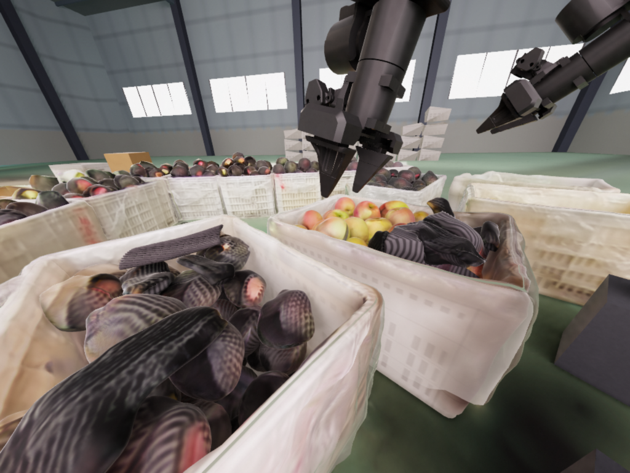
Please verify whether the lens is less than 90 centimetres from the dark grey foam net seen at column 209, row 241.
yes

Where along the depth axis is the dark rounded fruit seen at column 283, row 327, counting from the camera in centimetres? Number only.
26.5

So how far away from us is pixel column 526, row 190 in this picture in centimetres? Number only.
78.2

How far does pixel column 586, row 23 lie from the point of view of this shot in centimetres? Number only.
31.8

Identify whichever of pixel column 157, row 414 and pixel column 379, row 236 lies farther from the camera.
pixel column 379, row 236

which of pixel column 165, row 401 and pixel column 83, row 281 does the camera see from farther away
pixel column 83, row 281

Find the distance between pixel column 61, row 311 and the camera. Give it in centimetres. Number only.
27.1

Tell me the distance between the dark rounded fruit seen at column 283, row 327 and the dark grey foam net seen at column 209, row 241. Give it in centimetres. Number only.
24.0

